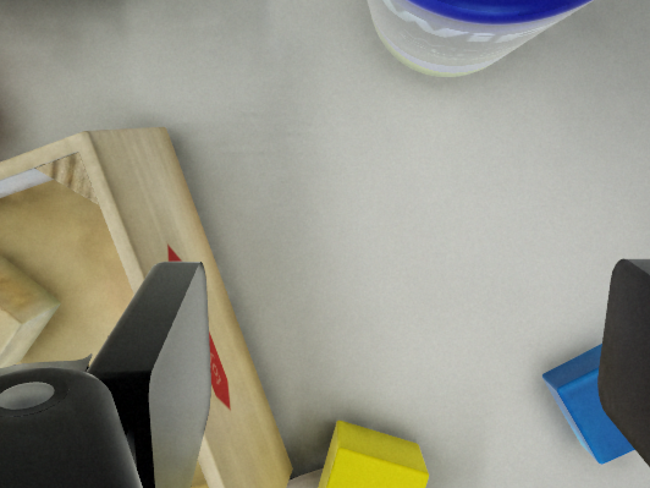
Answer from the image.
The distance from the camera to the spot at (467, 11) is 99 millimeters.
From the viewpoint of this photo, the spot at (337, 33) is 233 millimeters away.
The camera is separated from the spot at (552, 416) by 247 millimeters.
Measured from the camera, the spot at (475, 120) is 233 millimeters away.
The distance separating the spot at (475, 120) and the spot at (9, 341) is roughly 169 millimeters.
